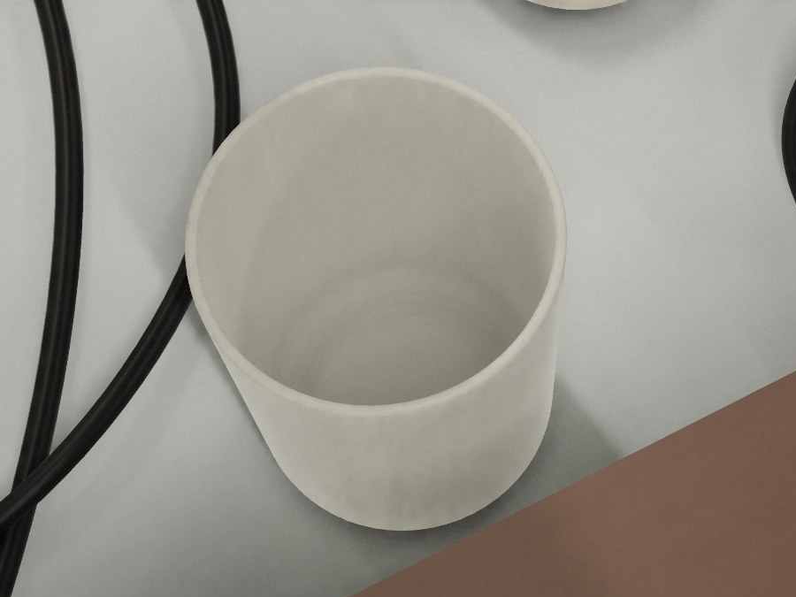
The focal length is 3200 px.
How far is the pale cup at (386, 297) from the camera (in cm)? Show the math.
Physical size ≈ 6.1 cm
Edges: (232, 379), (564, 204)
Apparent size = √((564 - 232)² + (379 - 204)²) = 375 px
Depth = focal length × physical size / apparent size = 3200 × 6.1 / 375 = 52.1 cm
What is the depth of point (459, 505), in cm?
56.9
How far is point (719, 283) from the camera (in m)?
0.604
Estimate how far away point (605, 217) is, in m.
0.610
